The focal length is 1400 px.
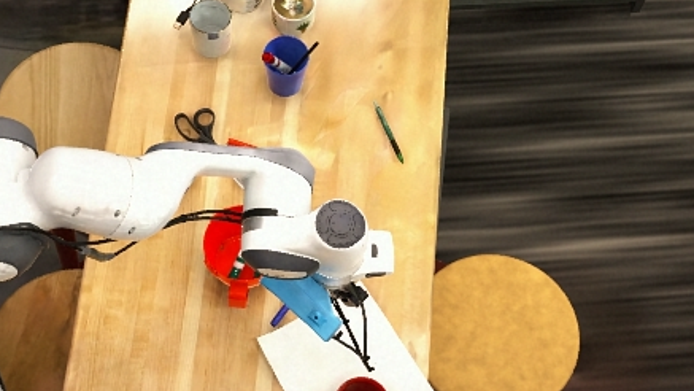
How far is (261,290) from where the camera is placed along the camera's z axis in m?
2.372

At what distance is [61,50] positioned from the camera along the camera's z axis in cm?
291.8

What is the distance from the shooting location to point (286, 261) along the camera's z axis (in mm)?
1932

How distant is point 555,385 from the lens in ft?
8.762

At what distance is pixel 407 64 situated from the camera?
2.577 metres

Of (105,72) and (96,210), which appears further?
(105,72)

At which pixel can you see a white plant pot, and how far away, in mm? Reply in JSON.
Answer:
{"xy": [286, 3], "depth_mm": 2563}

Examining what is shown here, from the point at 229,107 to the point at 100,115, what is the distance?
0.445m

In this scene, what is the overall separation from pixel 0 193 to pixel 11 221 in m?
0.041

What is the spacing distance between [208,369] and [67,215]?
617 millimetres

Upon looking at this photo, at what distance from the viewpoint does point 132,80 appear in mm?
2530

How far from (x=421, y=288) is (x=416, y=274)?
0.027 metres

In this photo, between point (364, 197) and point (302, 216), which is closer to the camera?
point (302, 216)

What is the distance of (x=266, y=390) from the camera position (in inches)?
90.48

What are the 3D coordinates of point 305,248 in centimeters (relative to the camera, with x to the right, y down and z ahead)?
(-5.7, 7.3, 192.0)

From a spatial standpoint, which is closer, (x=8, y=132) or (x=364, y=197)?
(x=8, y=132)

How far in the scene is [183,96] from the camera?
8.275 ft

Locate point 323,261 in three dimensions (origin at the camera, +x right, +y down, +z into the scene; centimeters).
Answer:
(-3.3, 9.1, 194.6)

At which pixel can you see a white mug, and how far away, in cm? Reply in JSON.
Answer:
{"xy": [207, 40], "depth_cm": 249.1}
